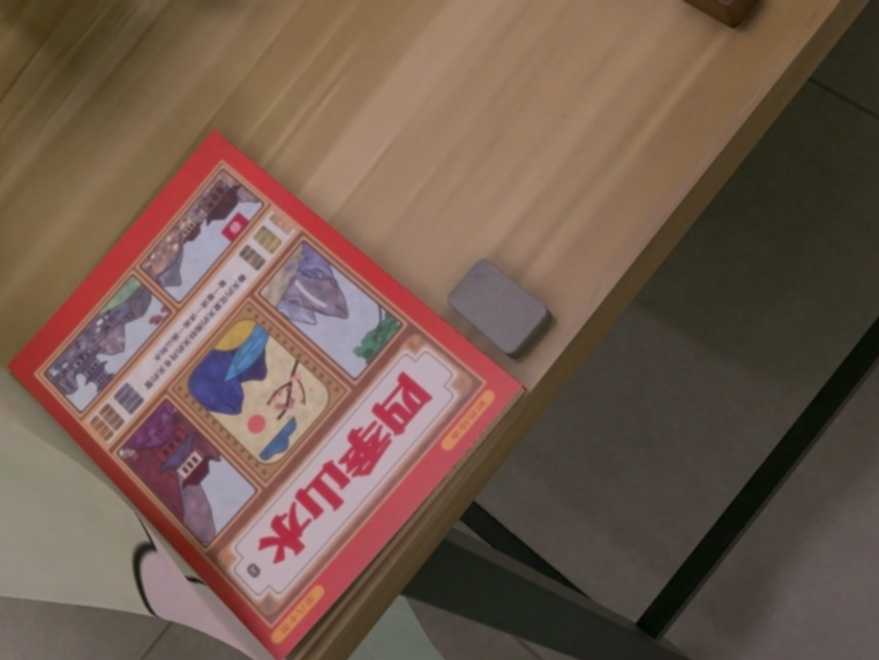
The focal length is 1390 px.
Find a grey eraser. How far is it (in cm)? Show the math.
Location: (488, 306)
Opposite edges: (479, 330), (519, 285)
Size in pixels = √((519 - 479)² + (330 - 285)²) = 60 px
Actual size ≈ 2.5 cm
Depth = focal length · actual size / size in pixels = 1390 · 2.5 / 60 = 57.9 cm
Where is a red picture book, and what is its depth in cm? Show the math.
Location: (276, 403)
Opposite edges: (148, 520), (367, 257)
Size in pixels = √((367 - 148)² + (520 - 257)²) = 342 px
Actual size ≈ 14.7 cm
Depth = focal length · actual size / size in pixels = 1390 · 14.7 / 342 = 59.7 cm
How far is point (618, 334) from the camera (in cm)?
135.0
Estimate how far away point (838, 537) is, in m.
1.22
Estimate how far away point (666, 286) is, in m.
1.35
